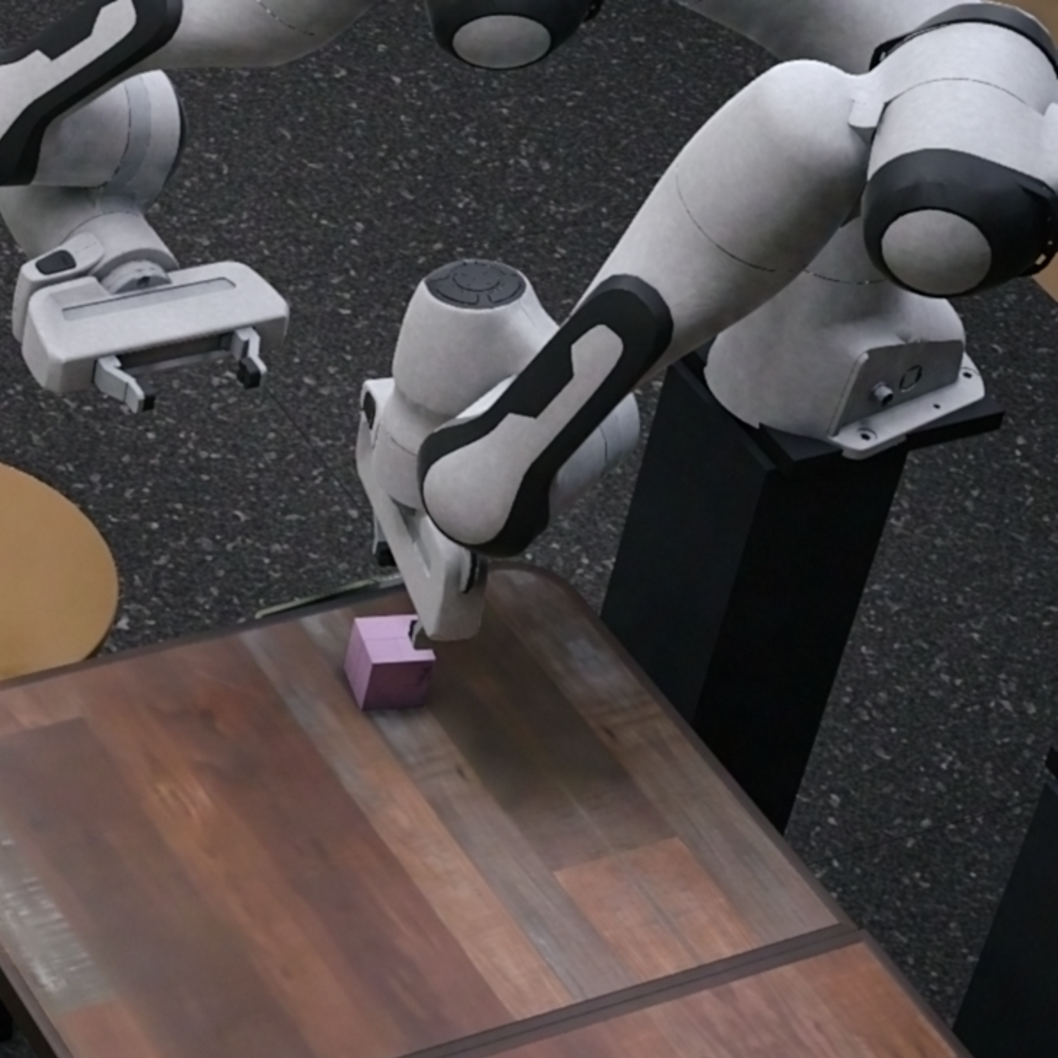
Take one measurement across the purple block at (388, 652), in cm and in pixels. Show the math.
Physical size ≈ 6.9 cm
Endpoints: (386, 617), (392, 709)
Apparent size = √((392 − 386)² + (709 − 617)²) = 92 px
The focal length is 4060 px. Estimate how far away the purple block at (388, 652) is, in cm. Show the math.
Distance = focal length × physical size / apparent size = 4060 × 6.9 / 92 = 304.5 cm
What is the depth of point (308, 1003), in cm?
277.5
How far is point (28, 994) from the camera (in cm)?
273.9
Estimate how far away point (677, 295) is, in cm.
260.2
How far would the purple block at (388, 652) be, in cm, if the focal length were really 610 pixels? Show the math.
Distance = focal length × physical size / apparent size = 610 × 6.9 / 92 = 45.8 cm
